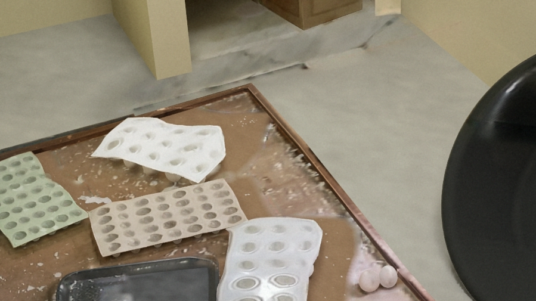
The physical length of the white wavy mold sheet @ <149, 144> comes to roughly 1 foot.
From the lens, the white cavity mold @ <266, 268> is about 7 feet away.
